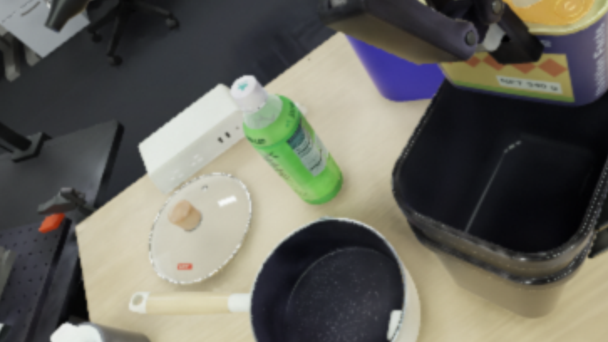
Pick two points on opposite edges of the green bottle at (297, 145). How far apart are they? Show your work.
Real span ≈ 6.4 cm
Edge pixels: (271, 167), (314, 132)
Span in the image = √((314 - 271)² + (167 - 132)²) = 55 px
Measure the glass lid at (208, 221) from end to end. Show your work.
Real span ≈ 16.8 cm
Edge pixels: (157, 272), (244, 186)
Span in the image = √((244 - 157)² + (272 - 186)²) = 122 px
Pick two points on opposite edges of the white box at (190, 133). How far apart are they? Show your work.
Real span ≈ 8.9 cm
Edge pixels: (176, 115), (210, 160)
Span in the image = √((210 - 176)² + (160 - 115)²) = 56 px
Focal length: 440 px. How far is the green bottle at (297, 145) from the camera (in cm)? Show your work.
Distance = focal length × real span / span in the image = 440 × 6.4 / 55 = 51.2 cm
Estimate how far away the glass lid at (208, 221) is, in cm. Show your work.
Distance = focal length × real span / span in the image = 440 × 16.8 / 122 = 60.6 cm
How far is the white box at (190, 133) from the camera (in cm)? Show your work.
Distance = focal length × real span / span in the image = 440 × 8.9 / 56 = 69.9 cm
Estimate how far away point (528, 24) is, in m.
0.194
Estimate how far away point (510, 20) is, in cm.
18.2
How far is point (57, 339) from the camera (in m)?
0.524
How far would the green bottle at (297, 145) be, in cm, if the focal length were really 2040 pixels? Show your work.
Distance = focal length × real span / span in the image = 2040 × 6.4 / 55 = 237.4 cm
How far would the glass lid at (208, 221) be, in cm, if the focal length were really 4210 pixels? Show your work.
Distance = focal length × real span / span in the image = 4210 × 16.8 / 122 = 579.7 cm
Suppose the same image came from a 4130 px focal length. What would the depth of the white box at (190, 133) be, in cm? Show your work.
Distance = focal length × real span / span in the image = 4130 × 8.9 / 56 = 656.4 cm
